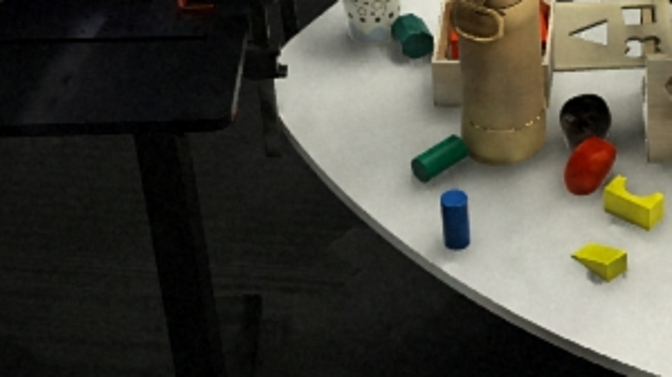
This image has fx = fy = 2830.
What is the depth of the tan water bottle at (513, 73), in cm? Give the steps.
Real size ≈ 9.1 cm
Edge pixels: (460, 76), (543, 72)
Apparent size = √((543 − 460)² + (76 − 72)²) = 83 px
Depth = focal length × real size / apparent size = 2830 × 9.1 / 83 = 310.3 cm
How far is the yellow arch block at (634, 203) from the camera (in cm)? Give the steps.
Real size ≈ 6.8 cm
Edge pixels: (604, 190), (662, 216)
Apparent size = √((662 − 604)² + (216 − 190)²) = 64 px
Depth = focal length × real size / apparent size = 2830 × 6.8 / 64 = 300.7 cm
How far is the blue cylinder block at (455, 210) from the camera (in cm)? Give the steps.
Real size ≈ 6.9 cm
Edge pixels: (455, 188), (455, 250)
Apparent size = 250 − 188 = 62 px
Depth = focal length × real size / apparent size = 2830 × 6.9 / 62 = 315.0 cm
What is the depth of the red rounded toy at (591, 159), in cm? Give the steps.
Real size ≈ 6.8 cm
Edge pixels: (574, 195), (602, 139)
Apparent size = √((602 − 574)² + (195 − 139)²) = 63 px
Depth = focal length × real size / apparent size = 2830 × 6.8 / 63 = 305.5 cm
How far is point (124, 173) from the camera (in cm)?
425.8
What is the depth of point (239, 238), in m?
4.121
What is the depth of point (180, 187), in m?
3.366
